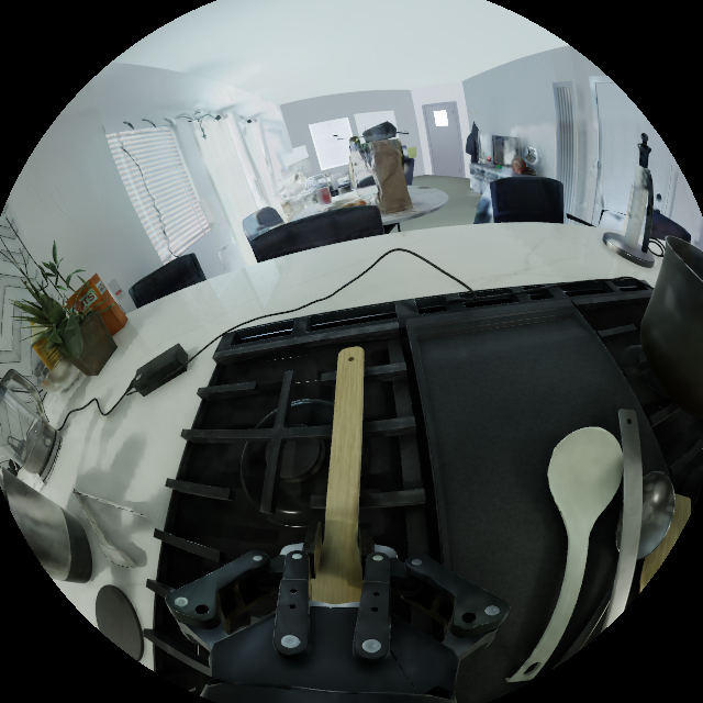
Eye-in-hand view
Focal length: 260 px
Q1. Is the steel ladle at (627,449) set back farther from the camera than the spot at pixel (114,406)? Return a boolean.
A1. false

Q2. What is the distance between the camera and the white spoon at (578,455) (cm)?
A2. approx. 13 cm

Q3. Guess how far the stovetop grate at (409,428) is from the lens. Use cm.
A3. approx. 20 cm

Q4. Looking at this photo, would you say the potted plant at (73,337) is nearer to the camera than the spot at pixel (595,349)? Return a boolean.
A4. false

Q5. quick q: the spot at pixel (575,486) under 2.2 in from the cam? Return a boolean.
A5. false

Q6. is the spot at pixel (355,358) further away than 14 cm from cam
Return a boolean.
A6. true

